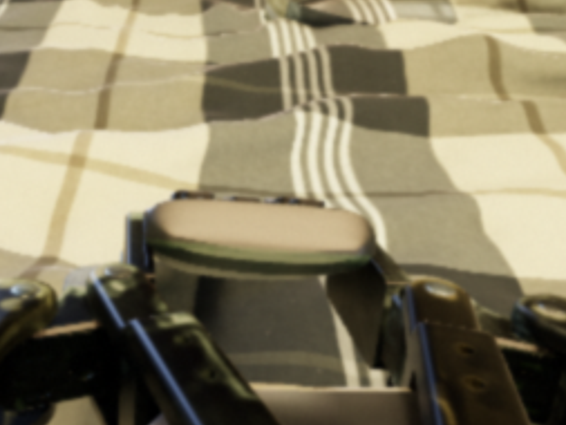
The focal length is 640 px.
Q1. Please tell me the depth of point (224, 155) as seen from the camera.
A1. about 0.396 m

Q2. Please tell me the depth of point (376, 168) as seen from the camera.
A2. about 0.436 m

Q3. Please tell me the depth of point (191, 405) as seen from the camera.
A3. about 0.081 m

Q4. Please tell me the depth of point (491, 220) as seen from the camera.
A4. about 0.399 m

